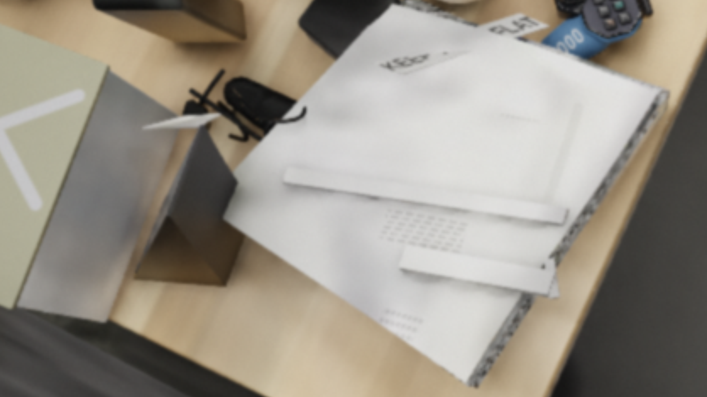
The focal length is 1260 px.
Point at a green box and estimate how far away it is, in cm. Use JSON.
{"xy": [5, 208], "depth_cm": 85.8}
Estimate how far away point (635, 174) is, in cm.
97.8
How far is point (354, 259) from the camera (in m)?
0.90
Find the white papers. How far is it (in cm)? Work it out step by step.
Position in the image: (406, 227)
Opposite edges: (348, 303), (527, 42)
Apparent span = √((527 - 348)² + (303 - 42)²) = 316 px
Physical span ≈ 23.5 cm
Depth = focal length × physical span / apparent span = 1260 × 23.5 / 316 = 93.7 cm
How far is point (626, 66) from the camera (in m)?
1.00
